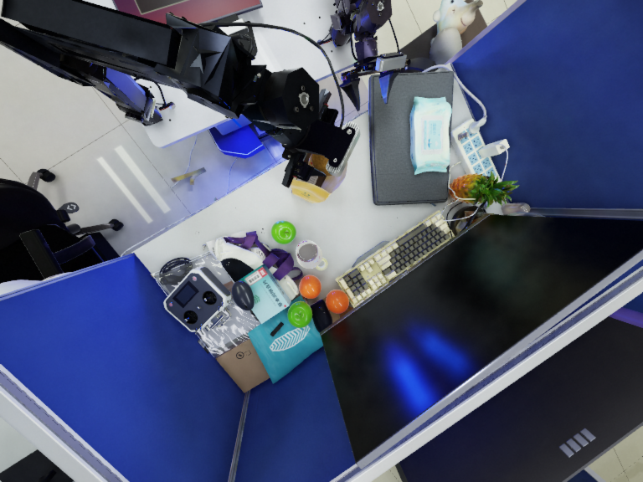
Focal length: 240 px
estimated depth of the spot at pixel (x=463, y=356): 38.8 cm
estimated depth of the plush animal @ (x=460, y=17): 95.5 cm
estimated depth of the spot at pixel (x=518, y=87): 67.6 cm
